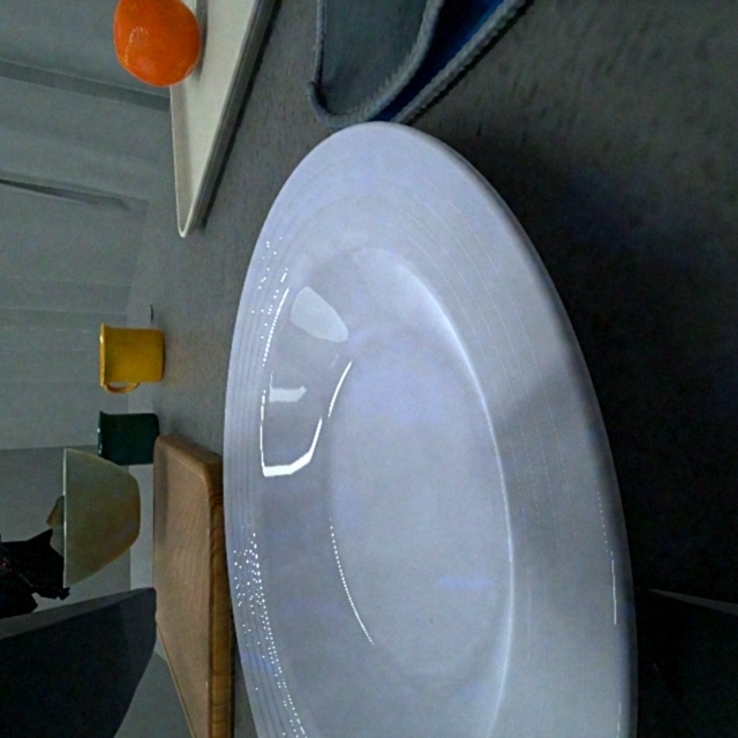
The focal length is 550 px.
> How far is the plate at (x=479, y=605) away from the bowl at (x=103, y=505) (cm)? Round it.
approx. 46cm
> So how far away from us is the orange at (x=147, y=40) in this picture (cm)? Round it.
approx. 46cm
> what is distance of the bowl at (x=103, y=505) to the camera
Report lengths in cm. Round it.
approx. 51cm
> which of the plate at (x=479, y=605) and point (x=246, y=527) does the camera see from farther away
point (x=246, y=527)
